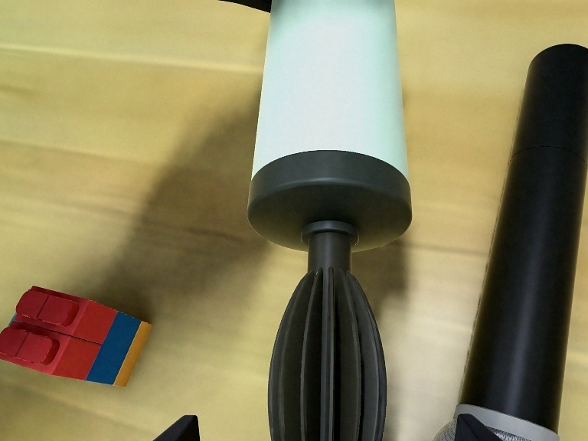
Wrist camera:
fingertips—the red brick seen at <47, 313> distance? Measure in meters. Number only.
0.145

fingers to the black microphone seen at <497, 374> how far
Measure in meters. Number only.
0.080

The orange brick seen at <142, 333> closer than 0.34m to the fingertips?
yes

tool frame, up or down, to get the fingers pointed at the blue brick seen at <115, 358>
down

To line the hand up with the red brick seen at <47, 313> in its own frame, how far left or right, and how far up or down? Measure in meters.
left by 0.117, down by 0.016

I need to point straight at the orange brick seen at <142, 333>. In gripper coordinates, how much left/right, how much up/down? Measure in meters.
left by 0.096, down by 0.048

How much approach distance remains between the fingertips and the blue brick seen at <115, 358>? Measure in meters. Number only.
0.099

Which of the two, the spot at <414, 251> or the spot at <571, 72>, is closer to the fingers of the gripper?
spot at <414, 251>

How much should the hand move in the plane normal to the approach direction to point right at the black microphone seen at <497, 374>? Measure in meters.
right by 0.059, down by 0.023

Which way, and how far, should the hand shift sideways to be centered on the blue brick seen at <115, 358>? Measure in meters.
left by 0.102

